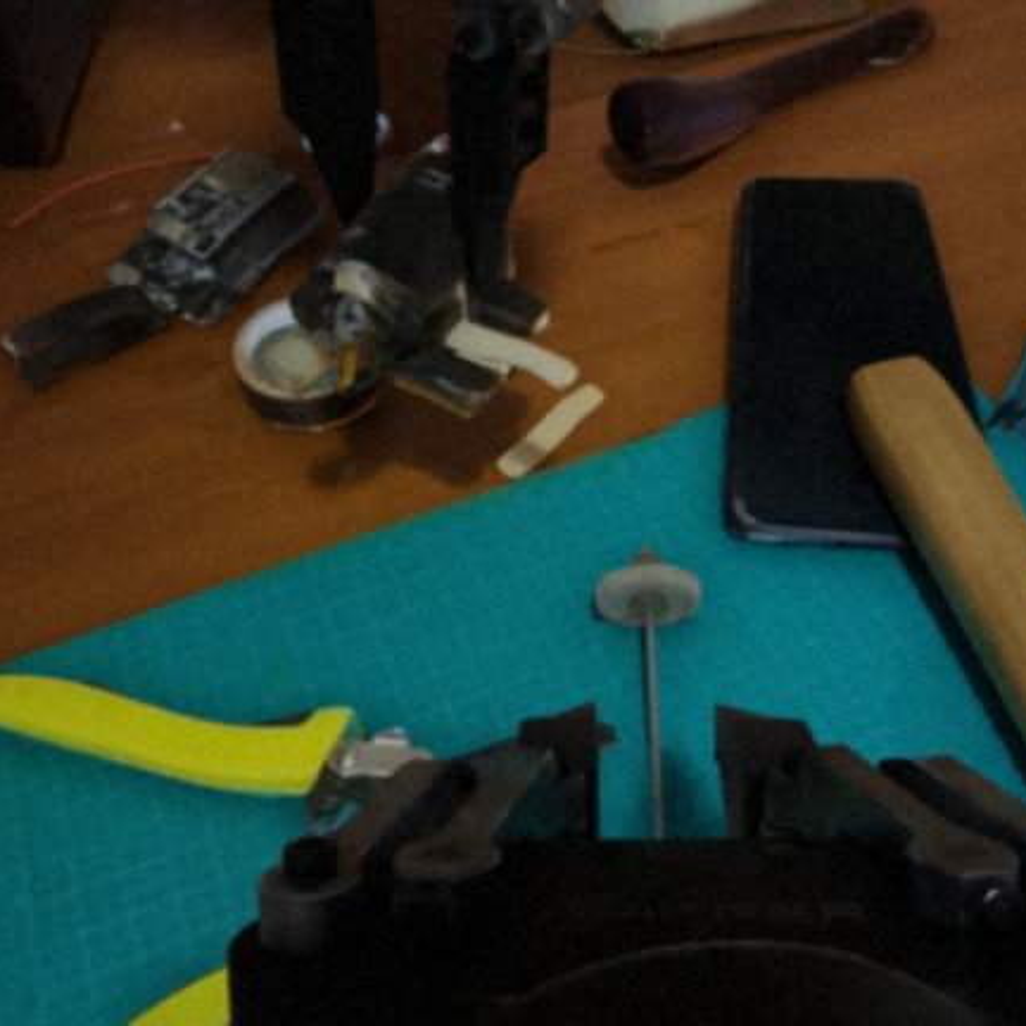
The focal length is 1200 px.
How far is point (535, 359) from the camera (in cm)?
28.1
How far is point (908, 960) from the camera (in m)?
0.112
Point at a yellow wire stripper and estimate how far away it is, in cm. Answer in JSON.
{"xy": [48, 704], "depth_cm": 28.6}
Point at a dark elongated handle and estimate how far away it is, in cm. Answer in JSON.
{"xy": [689, 112], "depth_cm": 41.0}
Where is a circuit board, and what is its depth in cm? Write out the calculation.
Pixel: (193, 281)
Endpoints: (170, 194), (252, 286)
Apparent size = √((252 - 170)² + (286 - 194)²) = 123 px
Real size ≈ 4.2 cm
Depth = focal length · real size / apparent size = 1200 · 4.2 / 123 = 41.0 cm
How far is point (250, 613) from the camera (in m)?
0.316
